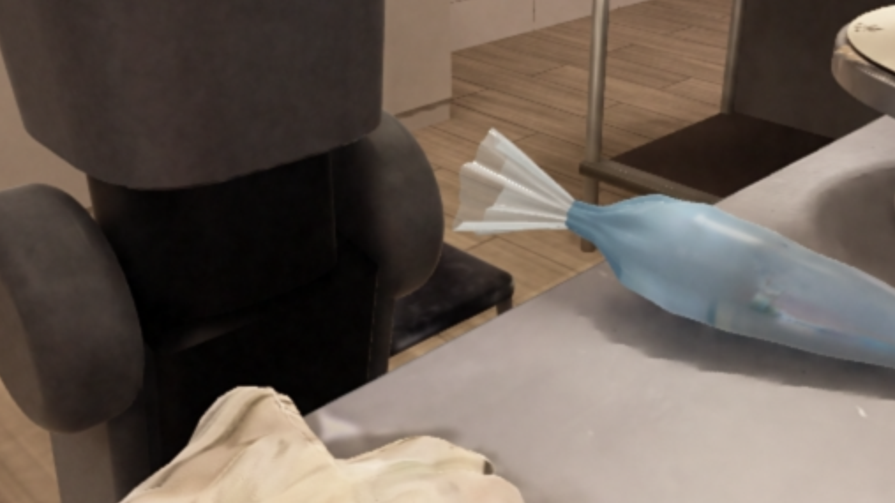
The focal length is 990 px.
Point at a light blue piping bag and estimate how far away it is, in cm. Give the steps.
Location: (687, 242)
Edges: (711, 326), (748, 220)
Size in pixels = sqrt((748 - 711)^2 + (326 - 220)^2) = 112 px
Physical size ≈ 6.0 cm
Distance from the camera = focal length * physical size / size in pixels = 990 * 6.0 / 112 = 53.0 cm
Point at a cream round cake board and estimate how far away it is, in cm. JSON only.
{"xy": [887, 32], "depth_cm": 64.1}
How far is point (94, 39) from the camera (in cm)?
45.2
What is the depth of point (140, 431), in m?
0.580
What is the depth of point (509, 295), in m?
1.437
